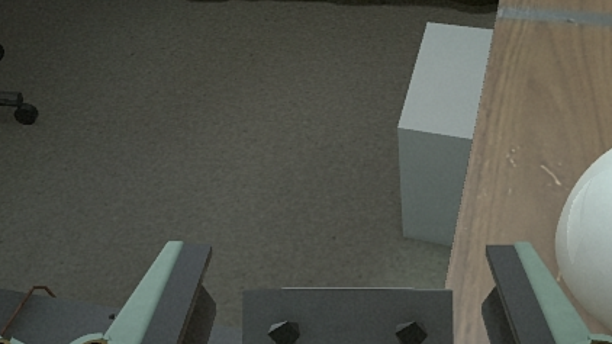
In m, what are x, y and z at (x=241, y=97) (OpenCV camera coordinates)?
(-0.169, -0.195, 2.057)

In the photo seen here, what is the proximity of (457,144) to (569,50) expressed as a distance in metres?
0.819

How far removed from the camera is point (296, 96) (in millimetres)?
2035

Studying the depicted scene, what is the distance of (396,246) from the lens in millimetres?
1617

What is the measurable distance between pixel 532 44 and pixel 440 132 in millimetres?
809

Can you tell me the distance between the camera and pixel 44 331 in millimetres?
1083

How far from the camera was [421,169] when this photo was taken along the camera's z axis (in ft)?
4.862

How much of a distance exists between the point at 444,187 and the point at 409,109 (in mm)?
167

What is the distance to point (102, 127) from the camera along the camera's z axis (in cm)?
203.3

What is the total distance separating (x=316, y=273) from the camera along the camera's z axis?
1.589 meters

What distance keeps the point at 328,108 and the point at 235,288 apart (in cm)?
59.4

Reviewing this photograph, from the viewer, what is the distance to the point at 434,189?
150.6 cm

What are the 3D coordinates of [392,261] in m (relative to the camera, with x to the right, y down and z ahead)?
(0.176, 0.183, 1.587)

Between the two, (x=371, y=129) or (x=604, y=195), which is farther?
(x=371, y=129)

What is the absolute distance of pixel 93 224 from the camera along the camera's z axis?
1.772m

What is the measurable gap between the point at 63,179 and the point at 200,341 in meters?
1.786

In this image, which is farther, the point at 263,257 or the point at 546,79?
the point at 263,257

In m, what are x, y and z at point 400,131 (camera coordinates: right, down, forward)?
(0.176, -0.075, 1.437)

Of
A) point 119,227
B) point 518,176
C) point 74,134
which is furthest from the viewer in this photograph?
point 74,134

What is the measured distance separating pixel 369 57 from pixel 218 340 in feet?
4.101

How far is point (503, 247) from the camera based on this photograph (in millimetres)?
206

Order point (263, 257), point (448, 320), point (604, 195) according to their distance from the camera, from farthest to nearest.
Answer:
point (263, 257)
point (604, 195)
point (448, 320)
